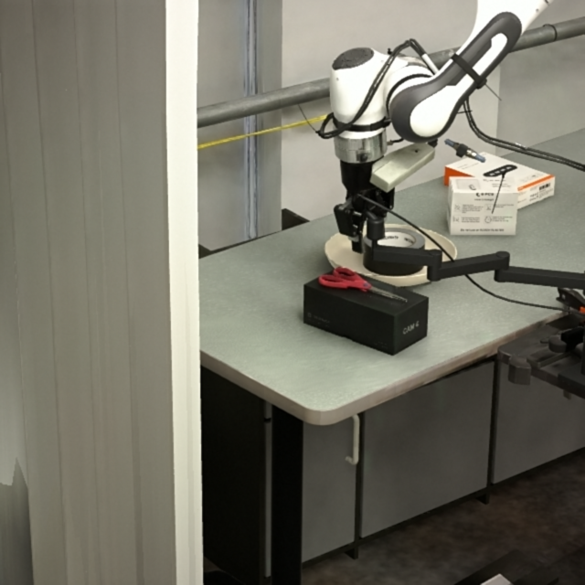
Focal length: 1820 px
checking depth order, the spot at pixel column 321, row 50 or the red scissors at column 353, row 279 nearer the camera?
the red scissors at column 353, row 279
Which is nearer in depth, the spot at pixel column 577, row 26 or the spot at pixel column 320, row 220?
the spot at pixel column 320, row 220
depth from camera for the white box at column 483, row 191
3.57 m
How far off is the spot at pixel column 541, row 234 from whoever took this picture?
3.61 m
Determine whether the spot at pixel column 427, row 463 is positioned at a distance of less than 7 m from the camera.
yes
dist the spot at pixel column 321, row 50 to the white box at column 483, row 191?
0.59 m
